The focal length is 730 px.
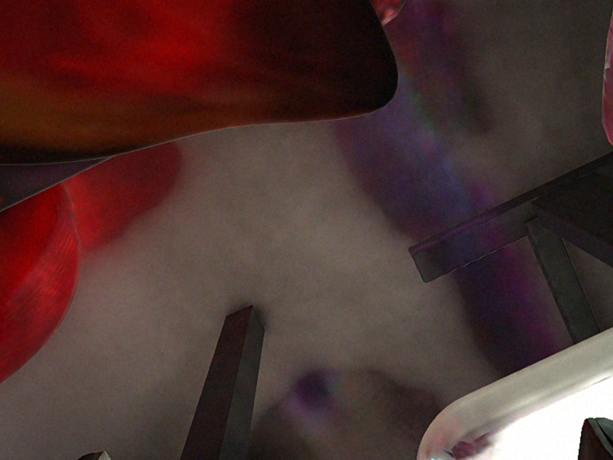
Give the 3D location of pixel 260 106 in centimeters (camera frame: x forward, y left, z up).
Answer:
(53.5, 3.3, 8.9)

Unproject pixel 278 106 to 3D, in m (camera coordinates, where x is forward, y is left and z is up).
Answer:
(0.536, 0.020, 0.090)

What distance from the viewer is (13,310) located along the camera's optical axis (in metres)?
0.864

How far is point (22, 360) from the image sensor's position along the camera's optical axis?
94.7cm

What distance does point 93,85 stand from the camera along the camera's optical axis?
0.528 m

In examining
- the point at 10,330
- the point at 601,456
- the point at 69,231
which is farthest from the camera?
the point at 69,231

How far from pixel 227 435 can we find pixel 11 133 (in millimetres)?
327

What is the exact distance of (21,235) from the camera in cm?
85.0

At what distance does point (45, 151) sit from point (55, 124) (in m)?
0.024

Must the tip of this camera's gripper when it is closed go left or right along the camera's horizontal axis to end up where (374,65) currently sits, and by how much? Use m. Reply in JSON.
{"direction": "right", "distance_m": 0.045}

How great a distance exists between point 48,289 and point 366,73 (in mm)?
544

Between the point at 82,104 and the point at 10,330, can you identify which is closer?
the point at 82,104

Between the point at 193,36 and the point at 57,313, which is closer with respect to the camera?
the point at 193,36

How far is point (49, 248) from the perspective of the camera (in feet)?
2.943

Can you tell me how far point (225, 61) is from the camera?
52.1cm

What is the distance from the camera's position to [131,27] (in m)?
0.519

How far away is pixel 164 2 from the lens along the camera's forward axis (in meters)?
0.513

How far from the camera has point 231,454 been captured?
665 mm

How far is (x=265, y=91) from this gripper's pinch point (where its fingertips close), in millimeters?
457

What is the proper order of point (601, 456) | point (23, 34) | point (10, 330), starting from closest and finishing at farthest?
point (601, 456), point (23, 34), point (10, 330)

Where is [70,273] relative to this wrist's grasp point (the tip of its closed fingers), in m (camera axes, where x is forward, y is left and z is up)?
(0.854, 0.304, -0.023)

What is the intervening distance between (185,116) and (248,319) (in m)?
0.505

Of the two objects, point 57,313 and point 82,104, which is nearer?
point 82,104

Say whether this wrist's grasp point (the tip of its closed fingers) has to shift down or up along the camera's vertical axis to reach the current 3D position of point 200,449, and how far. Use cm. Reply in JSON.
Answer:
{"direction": "down", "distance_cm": 16.4}

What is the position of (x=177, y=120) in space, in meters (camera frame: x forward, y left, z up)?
(0.541, 0.094, 0.079)

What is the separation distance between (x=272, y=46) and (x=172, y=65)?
0.073 metres

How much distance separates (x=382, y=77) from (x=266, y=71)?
8.7 cm
